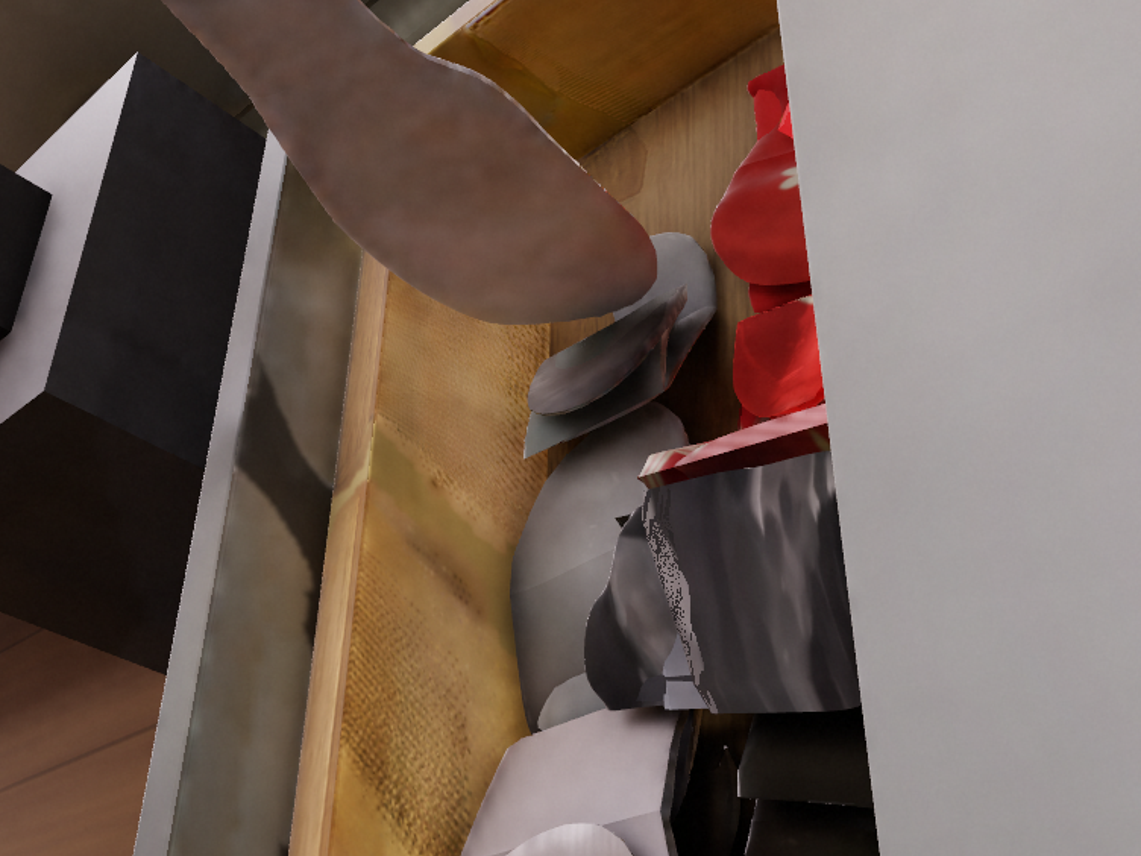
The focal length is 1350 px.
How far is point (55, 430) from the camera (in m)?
0.392
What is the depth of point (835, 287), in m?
0.168
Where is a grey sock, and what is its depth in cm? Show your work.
Pixel: (686, 280)
Edge pixels: (539, 452), (707, 257)
Size in pixels = sqrt((707 - 539)^2 + (452 - 257)^2) = 257 px
True size ≈ 7.2 cm
Depth = focal length * true size / size in pixels = 1350 * 7.2 / 257 = 37.8 cm
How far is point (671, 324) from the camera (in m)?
0.354
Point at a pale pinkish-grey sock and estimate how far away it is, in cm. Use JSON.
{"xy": [522, 237], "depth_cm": 32.9}
